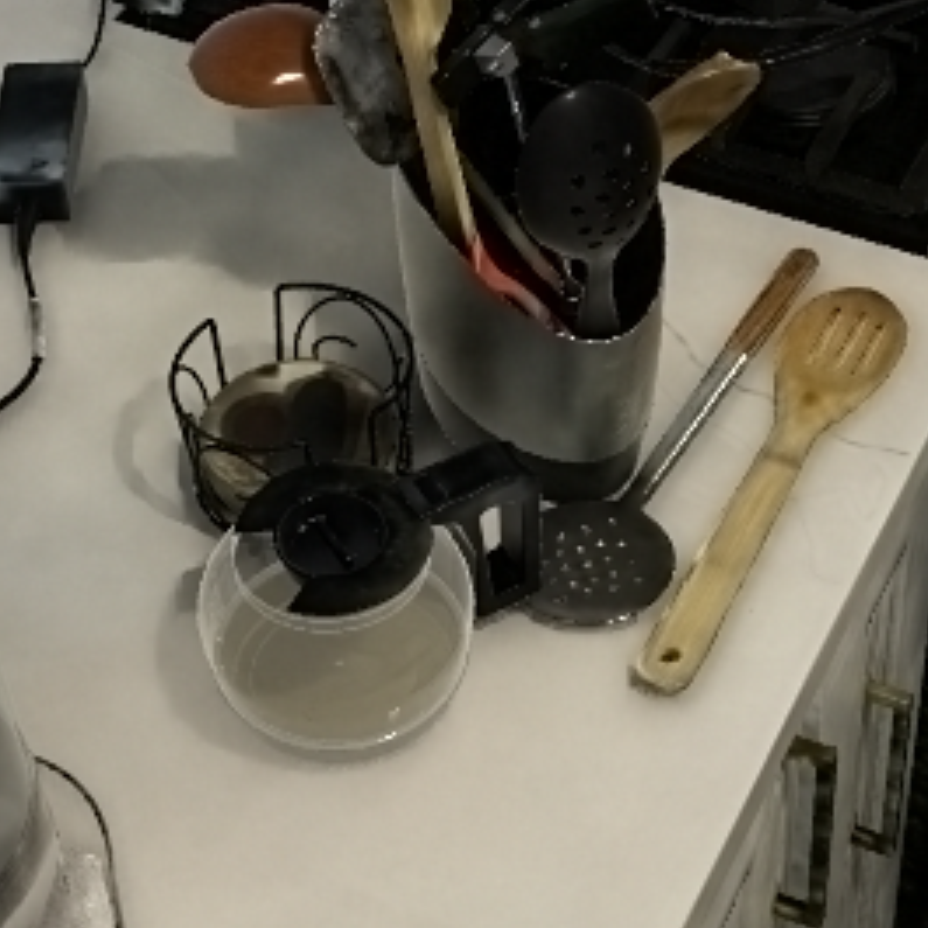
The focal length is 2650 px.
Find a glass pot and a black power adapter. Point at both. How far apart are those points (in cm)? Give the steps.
Glass pot: at (348, 590), depth ≈ 118.2 cm
Black power adapter: at (29, 120), depth ≈ 154.7 cm
Gap across the image ≈ 30.3 cm
Depth gap = 154.7 - 118.2 = 36.5 cm
Total distance = √(gap across the image² + depth gap²) = √(30.3² + 36.5²) = 47.4 cm
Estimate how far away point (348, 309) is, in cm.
146.8
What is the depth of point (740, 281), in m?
1.481
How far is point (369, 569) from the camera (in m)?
1.191
